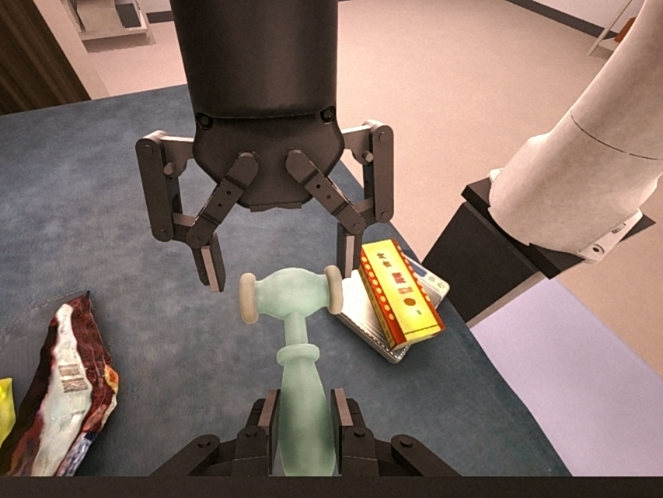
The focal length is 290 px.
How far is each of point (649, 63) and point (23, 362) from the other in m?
0.651

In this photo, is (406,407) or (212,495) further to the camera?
(406,407)

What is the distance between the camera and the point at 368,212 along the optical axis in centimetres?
18.8

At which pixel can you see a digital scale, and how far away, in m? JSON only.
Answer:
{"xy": [358, 320], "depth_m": 0.320}

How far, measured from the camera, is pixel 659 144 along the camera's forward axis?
0.962ft

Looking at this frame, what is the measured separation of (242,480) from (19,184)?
2.038 ft

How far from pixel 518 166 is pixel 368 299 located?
0.282 m

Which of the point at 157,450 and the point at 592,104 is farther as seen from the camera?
the point at 592,104

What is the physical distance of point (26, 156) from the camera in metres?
0.433

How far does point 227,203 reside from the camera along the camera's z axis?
0.510ft

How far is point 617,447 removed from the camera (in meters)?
0.657

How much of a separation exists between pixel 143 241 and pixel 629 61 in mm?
552

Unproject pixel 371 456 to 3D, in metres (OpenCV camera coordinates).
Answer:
(0.015, 0.079, 0.110)

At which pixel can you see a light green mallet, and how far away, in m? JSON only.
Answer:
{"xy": [299, 400], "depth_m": 0.150}

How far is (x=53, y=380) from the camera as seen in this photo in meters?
0.220

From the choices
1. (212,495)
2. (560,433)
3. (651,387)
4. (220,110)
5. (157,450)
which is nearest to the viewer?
(212,495)

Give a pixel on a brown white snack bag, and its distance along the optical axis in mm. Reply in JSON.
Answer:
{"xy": [63, 401], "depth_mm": 212}

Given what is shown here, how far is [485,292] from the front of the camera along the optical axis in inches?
19.44

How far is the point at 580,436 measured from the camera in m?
0.659

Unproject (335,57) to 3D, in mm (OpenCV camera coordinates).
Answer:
(1, -89, 133)
